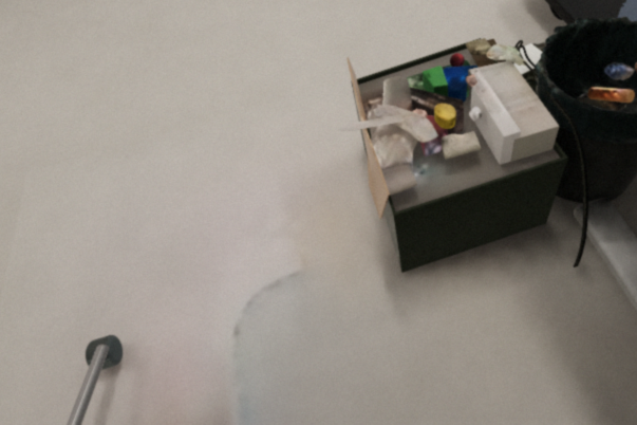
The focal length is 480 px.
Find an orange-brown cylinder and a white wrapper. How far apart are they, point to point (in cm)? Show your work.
Orange-brown cylinder: at (610, 94), depth ≈ 84.0 cm
White wrapper: at (424, 129), depth ≈ 78.7 cm
Difference across the image ≈ 33.6 cm
Depth difference = 84.0 − 78.7 = 5.3 cm
Straight-line distance = √(difference across the image² + depth difference²) = √(33.6² + 5.3²) = 34.0 cm
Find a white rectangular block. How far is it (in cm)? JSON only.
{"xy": [490, 106], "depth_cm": 79.2}
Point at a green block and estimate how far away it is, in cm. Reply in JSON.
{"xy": [438, 80], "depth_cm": 86.9}
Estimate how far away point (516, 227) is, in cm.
93.0
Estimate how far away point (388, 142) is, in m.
0.805
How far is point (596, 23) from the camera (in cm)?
87.4
